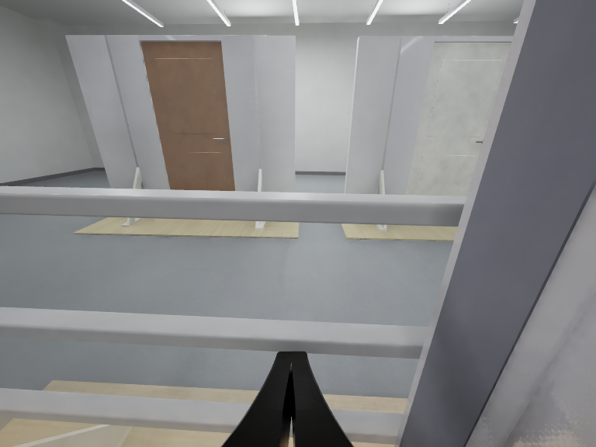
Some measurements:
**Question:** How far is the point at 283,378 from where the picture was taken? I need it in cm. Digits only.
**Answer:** 8.6

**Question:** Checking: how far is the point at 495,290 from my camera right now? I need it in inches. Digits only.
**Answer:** 1.9

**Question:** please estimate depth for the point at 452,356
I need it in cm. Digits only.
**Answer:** 6.1

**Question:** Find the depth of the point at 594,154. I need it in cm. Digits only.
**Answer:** 3.2

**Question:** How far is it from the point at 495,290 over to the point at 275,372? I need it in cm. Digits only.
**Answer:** 7.9

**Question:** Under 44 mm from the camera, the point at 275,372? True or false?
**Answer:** False

